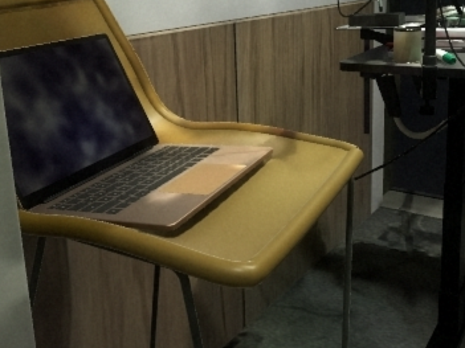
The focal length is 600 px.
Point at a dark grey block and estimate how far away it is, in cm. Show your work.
Pixel: (396, 16)
Opposite edges: (348, 21), (405, 18)
Apparent size = sqrt((405 - 348)^2 + (21 - 18)^2) = 57 px
Physical size: about 13.3 cm
Depth = focal length * physical size / apparent size = 600 * 13.3 / 57 = 140.0 cm
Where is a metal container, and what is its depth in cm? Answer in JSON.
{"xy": [406, 43], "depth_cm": 121.8}
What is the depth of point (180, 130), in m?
1.067
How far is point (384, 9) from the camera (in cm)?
241.9
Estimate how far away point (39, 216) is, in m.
0.710
